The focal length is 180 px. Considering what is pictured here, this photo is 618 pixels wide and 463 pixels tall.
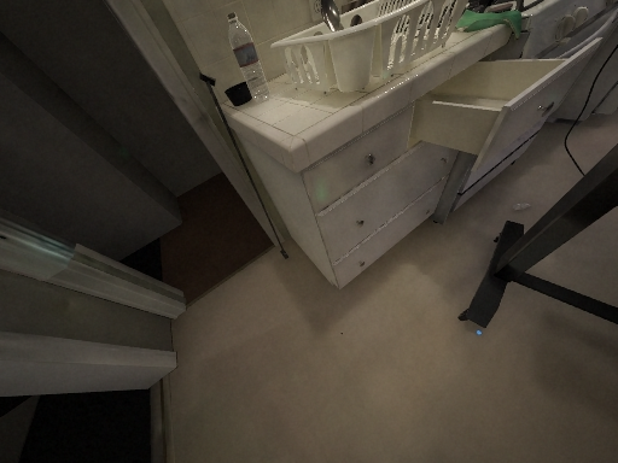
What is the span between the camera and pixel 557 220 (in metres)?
0.558

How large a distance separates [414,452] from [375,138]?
1.085 m

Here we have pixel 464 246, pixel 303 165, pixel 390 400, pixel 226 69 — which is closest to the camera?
pixel 303 165

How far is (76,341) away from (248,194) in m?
0.910

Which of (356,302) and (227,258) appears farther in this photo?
(227,258)

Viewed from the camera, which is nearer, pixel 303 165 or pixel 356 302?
pixel 303 165

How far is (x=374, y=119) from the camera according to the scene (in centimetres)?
42.6

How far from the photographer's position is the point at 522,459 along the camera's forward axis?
59.6cm

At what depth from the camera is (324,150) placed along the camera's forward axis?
0.394 m

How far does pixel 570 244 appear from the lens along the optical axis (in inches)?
36.88

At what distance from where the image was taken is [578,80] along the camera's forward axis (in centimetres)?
129.2

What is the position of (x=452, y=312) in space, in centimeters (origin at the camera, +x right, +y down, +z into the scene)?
(69.7, 39.7, 88.1)

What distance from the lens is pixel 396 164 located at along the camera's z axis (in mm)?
594

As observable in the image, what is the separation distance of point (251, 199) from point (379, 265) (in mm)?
867

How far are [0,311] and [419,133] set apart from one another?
4.868 ft

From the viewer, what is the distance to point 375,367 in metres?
0.826

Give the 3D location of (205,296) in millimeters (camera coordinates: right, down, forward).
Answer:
(-731, 458, 1281)
